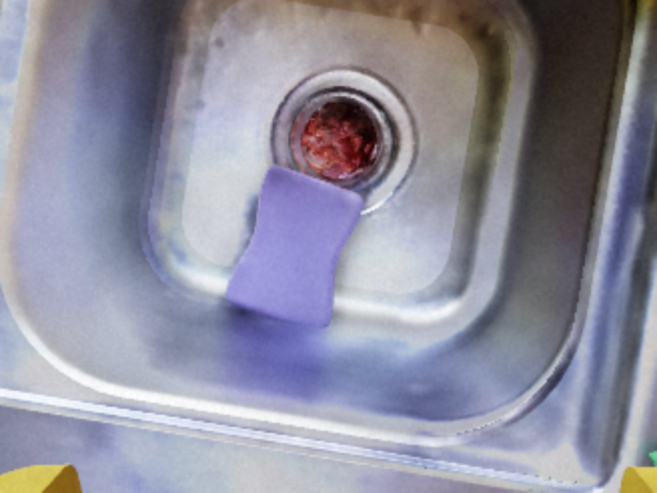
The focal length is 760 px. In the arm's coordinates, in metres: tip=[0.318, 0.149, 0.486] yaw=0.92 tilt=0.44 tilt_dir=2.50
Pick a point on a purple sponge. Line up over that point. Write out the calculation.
Purple sponge: at (271, 273)
Where the gripper would land: (363, 240)
Offset right in the image ≈ -0.064 m
Offset up in the image ≈ -0.021 m
Image right, in the arm's axes = (cos(yaw), sin(yaw)) = (cos(0.92), sin(0.92)) = (0.606, 0.796)
Image up, in the arm's axes = (-sin(yaw), cos(yaw)) = (-0.796, 0.606)
Move = offset right × image right + offset up × image up = -0.064 × (0.606, 0.796) + (-0.021) × (-0.796, 0.606) = (-0.022, -0.064) m
New position = tip + move = (0.318, 0.149) + (-0.022, -0.064) = (0.296, 0.085) m
Length of the move = √((-0.022)² + (-0.064)²) = 0.068 m
Lined up to begin with (within 0.02 m)? 0.068 ≥ 0.02, so no
